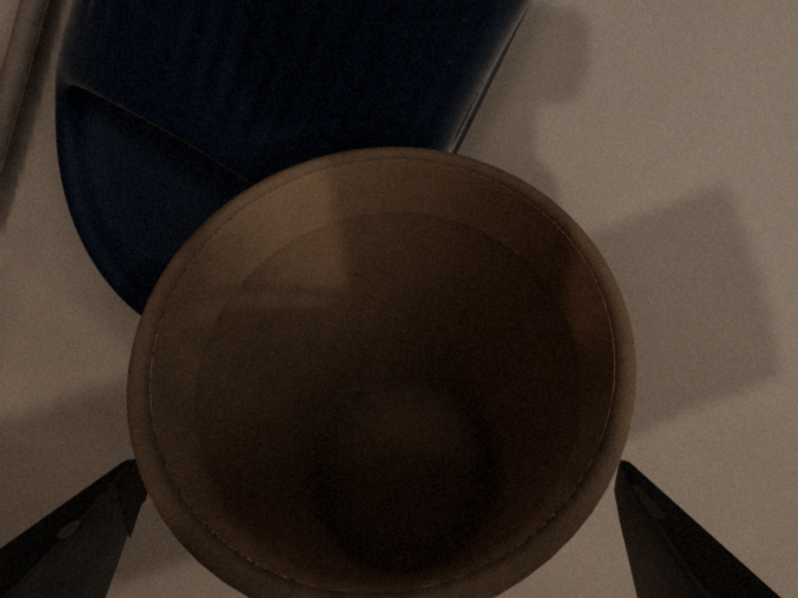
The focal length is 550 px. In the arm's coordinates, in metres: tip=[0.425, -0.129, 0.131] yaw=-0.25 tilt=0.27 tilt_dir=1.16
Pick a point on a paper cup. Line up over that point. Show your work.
Paper cup: pixel (356, 396)
Spot straight below the gripper: (390, 349)
Offset right in the image ~ -0.012 m
Offset up in the image ~ -0.019 m
Image right, in the arm's axes = (cos(yaw), sin(yaw)) = (cos(-0.25), sin(-0.25)) = (0.969, -0.247)
Image up, in the arm's axes = (-sin(yaw), cos(yaw)) = (0.247, 0.969)
Move = offset right * image right + offset up * image up = -0.012 * (0.969, -0.247) + (-0.019) * (0.247, 0.969) = (-0.016, -0.015) m
Goal = tip + move = (0.425, -0.129) + (-0.016, -0.015) = (0.409, -0.144) m
Length of the move = sqrt((-0.016)**2 + (-0.015)**2) = 0.022 m
Lined up before the move (within 0.02 m)? 0.022 >= 0.02, so no
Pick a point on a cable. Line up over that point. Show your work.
Cable: pixel (21, 31)
Spot straight below the gripper: (390, 349)
Offset right in the image ~ -0.105 m
Offset up in the image ~ 0.093 m
Image right, in the arm's axes = (cos(yaw), sin(yaw)) = (cos(-0.25), sin(-0.25)) = (0.969, -0.247)
Image up, in the arm's axes = (-sin(yaw), cos(yaw)) = (0.247, 0.969)
Move = offset right * image right + offset up * image up = -0.105 * (0.969, -0.247) + 0.093 * (0.247, 0.969) = (-0.079, 0.116) m
Goal = tip + move = (0.425, -0.129) + (-0.079, 0.116) = (0.346, -0.013) m
Length of the move = sqrt((-0.079)**2 + 0.116**2) = 0.140 m
Lined up before the move (within 0.02 m)? 0.140 >= 0.02, so no
